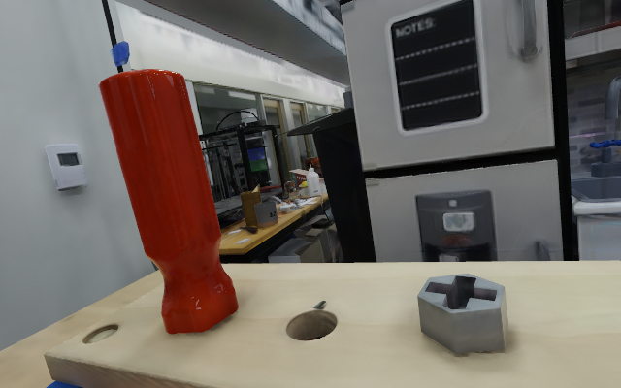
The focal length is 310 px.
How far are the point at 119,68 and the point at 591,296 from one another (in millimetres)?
1083

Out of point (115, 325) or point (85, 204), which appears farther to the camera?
point (85, 204)

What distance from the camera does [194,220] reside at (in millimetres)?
94

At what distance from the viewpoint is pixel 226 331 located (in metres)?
0.09

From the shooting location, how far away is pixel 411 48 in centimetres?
48.3

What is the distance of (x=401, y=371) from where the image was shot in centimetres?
6.7

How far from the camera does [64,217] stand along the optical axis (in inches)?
31.71

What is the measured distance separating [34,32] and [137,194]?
102.4cm

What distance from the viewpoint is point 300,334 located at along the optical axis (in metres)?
0.10

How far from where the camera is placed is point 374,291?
0.335ft

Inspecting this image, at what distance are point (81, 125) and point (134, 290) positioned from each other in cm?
63.4

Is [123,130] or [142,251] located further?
[142,251]

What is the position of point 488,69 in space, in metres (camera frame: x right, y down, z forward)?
(0.252, -0.176, 0.444)

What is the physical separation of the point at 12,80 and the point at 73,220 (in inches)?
13.91

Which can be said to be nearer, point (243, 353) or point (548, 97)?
point (243, 353)

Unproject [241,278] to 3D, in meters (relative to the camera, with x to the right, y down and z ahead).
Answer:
(-0.029, 0.036, 0.132)

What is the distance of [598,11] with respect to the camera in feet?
1.89
